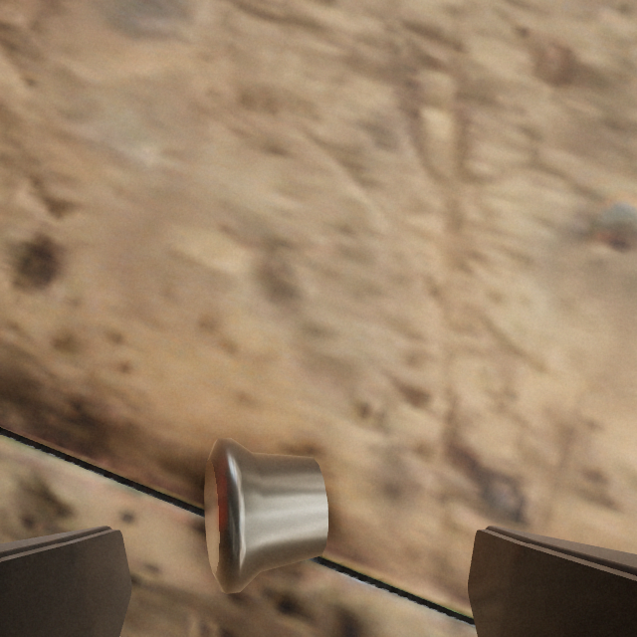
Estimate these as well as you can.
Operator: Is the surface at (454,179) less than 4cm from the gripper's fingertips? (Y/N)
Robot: N
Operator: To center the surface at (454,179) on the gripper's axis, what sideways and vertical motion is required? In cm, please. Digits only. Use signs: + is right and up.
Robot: (2.7, 3.2)
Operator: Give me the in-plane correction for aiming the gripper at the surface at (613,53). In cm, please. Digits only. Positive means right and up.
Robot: (5.8, 5.1)
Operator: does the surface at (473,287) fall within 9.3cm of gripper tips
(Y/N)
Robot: Y
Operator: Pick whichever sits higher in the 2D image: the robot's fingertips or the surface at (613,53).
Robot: the surface at (613,53)
